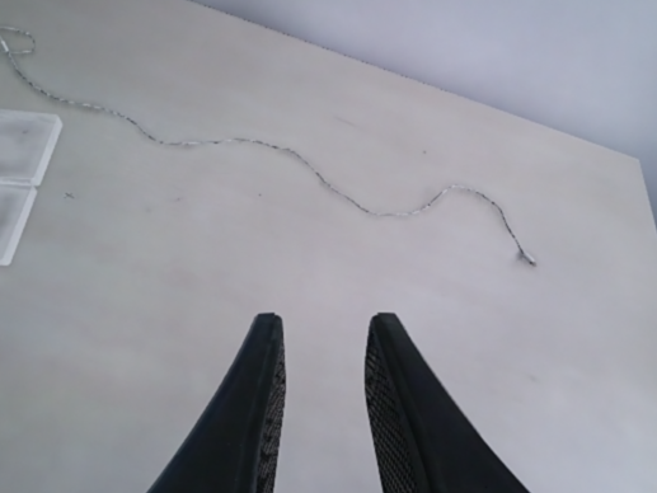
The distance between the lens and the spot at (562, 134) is 591 mm.
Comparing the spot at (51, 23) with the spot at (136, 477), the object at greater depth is the spot at (51, 23).
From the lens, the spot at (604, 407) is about 393 mm away.
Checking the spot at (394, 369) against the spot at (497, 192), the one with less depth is the spot at (394, 369).
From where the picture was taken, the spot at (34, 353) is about 299 mm away.
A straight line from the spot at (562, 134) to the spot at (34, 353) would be 734 mm long.
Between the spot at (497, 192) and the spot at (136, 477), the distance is 506 mm.
